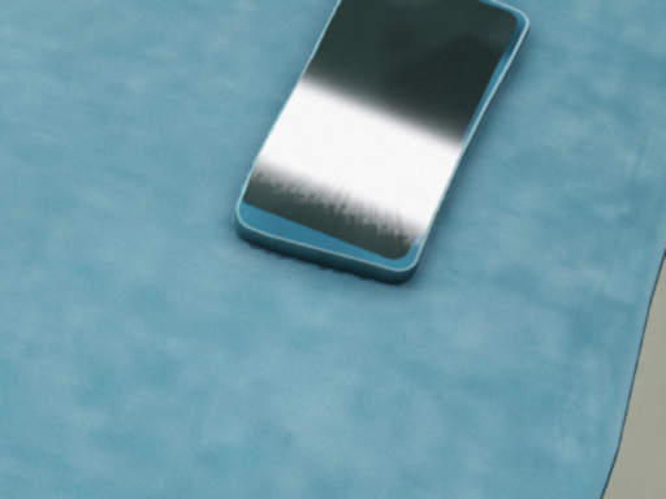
(1) What is the distance between the camera and the black smartphone seen at 399,163, in mm?
Solution: 963
(2) Which has more distance from the camera: the spot at 567,448 or the spot at 544,57?
Solution: spot at 544,57
(3) Taking 520 mm as the threshold, is the spot at 185,126 beyond it from the camera?
Solution: yes
